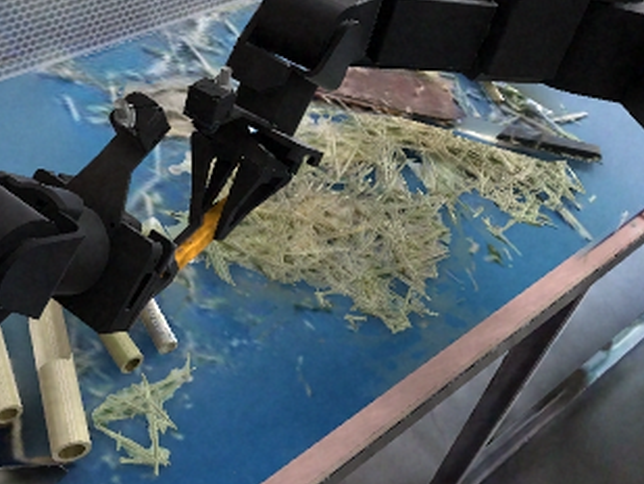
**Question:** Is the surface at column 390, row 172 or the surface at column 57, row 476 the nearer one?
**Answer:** The surface at column 57, row 476

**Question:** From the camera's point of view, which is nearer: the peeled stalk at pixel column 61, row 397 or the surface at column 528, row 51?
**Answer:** The peeled stalk at pixel column 61, row 397

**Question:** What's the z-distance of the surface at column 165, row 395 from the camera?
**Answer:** ~594 millimetres

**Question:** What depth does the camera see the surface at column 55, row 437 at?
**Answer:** ~531 millimetres

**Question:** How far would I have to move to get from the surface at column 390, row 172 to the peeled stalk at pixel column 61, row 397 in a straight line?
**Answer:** ~427 millimetres

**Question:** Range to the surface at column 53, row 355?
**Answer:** ~597 millimetres

